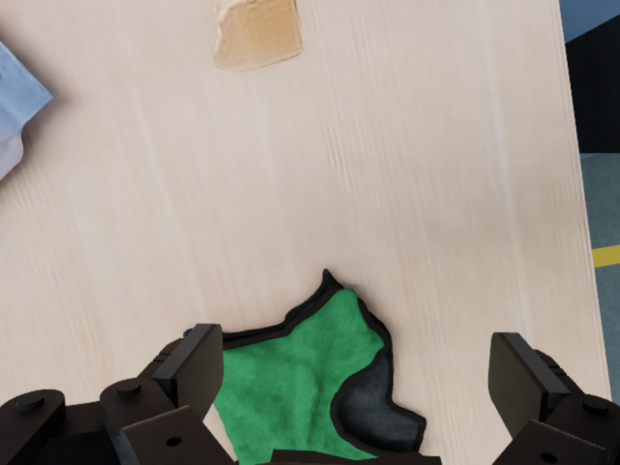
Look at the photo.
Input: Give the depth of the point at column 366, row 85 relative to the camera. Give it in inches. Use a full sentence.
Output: The point at column 366, row 85 lies at roughly 14.3 inches from the camera.
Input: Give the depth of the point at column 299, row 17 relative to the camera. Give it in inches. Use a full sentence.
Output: The point at column 299, row 17 lies at roughly 14.2 inches from the camera.
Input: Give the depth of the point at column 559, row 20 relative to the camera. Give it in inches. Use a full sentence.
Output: The point at column 559, row 20 lies at roughly 13.4 inches from the camera.
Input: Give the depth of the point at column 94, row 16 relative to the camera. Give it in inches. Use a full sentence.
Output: The point at column 94, row 16 lies at roughly 14.9 inches from the camera.
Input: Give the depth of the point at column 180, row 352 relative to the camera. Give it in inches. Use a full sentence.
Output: The point at column 180, row 352 lies at roughly 4.8 inches from the camera.
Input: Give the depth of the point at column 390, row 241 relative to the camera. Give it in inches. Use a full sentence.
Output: The point at column 390, row 241 lies at roughly 15.1 inches from the camera.
